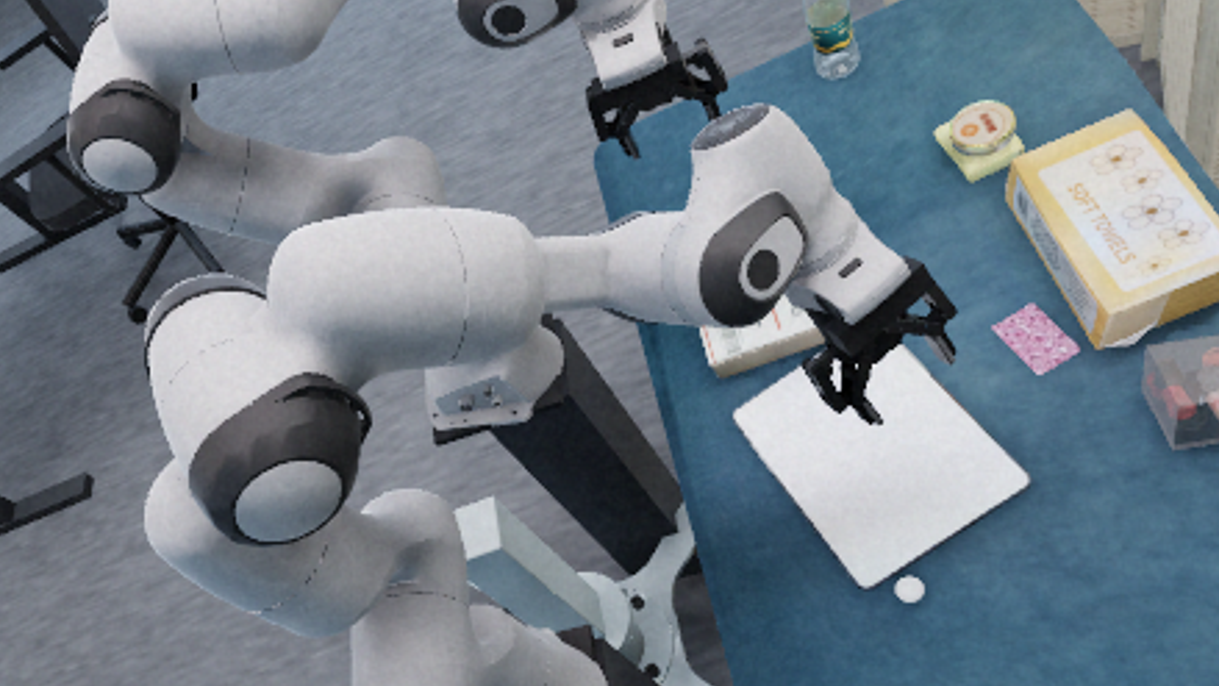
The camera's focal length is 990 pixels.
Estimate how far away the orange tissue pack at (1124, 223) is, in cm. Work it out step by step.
Actual span ≈ 25.3 cm
Opposite edges: (1070, 133), (1180, 316)
Span in the image = √((1180 - 1070)² + (316 - 133)²) = 214 px
Distance = focal length × actual span / span in the image = 990 × 25.3 / 214 = 117.0 cm
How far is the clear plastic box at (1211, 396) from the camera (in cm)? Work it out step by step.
Actual span ≈ 11.0 cm
Opposite edges: (1202, 336), (1218, 441)
Span in the image = √((1218 - 1202)² + (441 - 336)²) = 106 px
Distance = focal length × actual span / span in the image = 990 × 11.0 / 106 = 102.7 cm
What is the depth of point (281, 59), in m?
0.94
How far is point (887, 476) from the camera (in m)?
1.15
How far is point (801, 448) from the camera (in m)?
1.21
